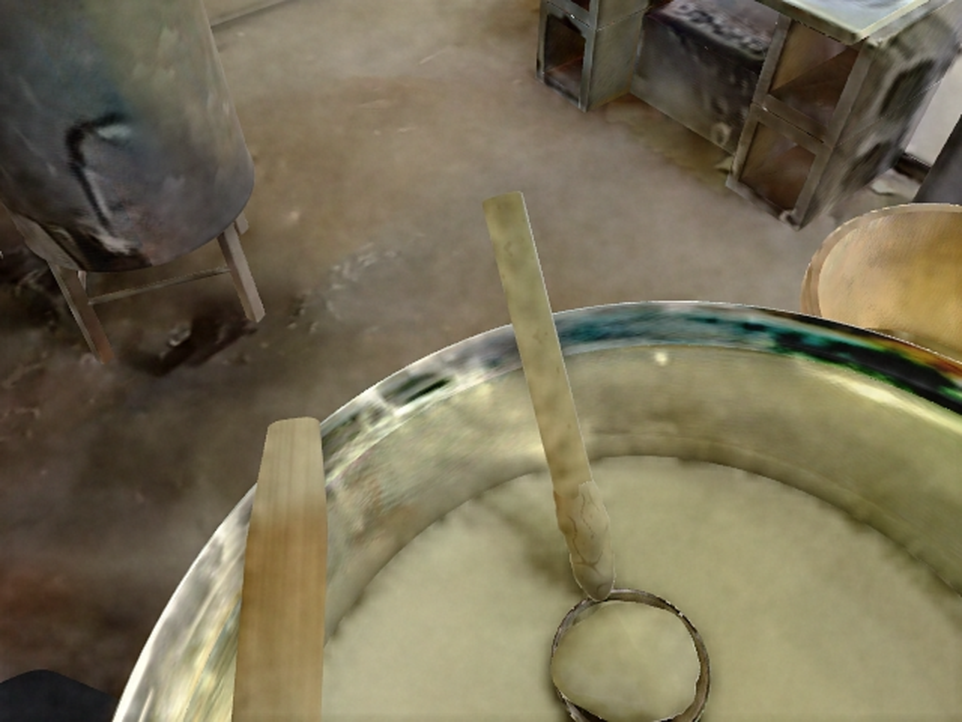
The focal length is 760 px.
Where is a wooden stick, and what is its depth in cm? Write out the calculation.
Position in the image: (293, 450)
Endpoints: (243, 568), (326, 571)
Span in pixels = sqrt((326 - 243)^2 + (571 - 568)^2) = 83 px
True span: about 4.4 cm
Depth = focal length * true span / span in pixels = 760 * 4.4 / 83 = 40.3 cm
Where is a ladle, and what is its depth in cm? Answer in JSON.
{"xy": [597, 673], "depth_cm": 45.3}
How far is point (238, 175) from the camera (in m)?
1.225
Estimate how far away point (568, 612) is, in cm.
48.6
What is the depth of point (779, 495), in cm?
54.3
